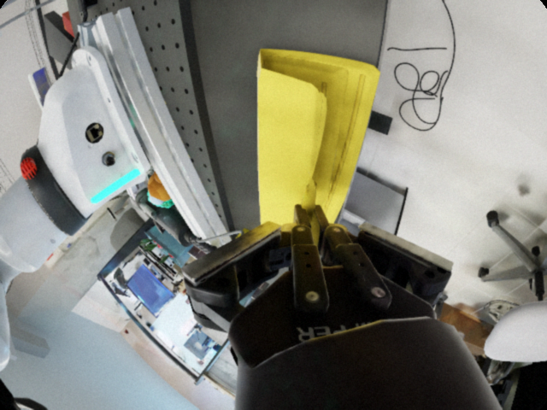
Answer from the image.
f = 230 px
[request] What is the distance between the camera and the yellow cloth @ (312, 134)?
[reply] ~5.1 in
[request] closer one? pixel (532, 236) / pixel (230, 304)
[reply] pixel (230, 304)
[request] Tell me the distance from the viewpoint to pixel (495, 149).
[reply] ~22.0 in
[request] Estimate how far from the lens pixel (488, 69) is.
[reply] ~16.4 in
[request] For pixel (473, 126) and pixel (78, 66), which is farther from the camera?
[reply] pixel (473, 126)
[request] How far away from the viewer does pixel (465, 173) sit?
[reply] ~27.5 in
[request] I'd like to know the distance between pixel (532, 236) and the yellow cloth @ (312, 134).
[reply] ~50.4 in
